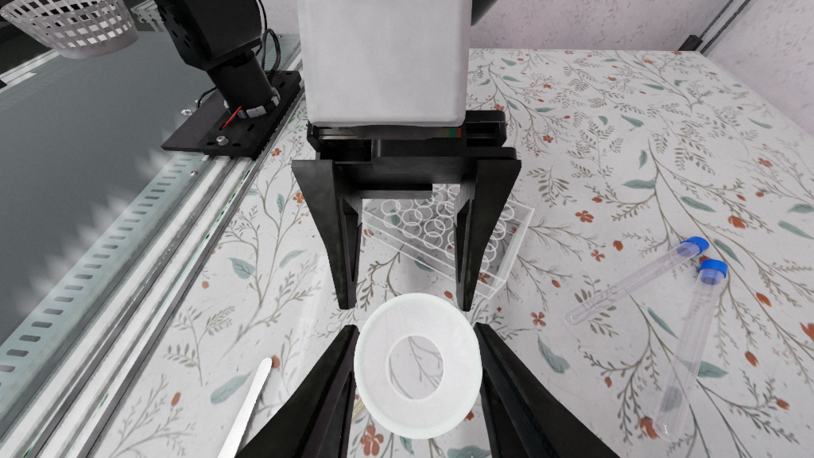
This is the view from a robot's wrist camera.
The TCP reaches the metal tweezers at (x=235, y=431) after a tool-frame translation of 0.119 m to the left, 0.119 m down and 0.011 m forward.
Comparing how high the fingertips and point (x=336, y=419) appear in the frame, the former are higher.
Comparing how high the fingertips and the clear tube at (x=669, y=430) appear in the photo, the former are higher.
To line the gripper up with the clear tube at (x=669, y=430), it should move 0.161 m to the right and 0.106 m down.
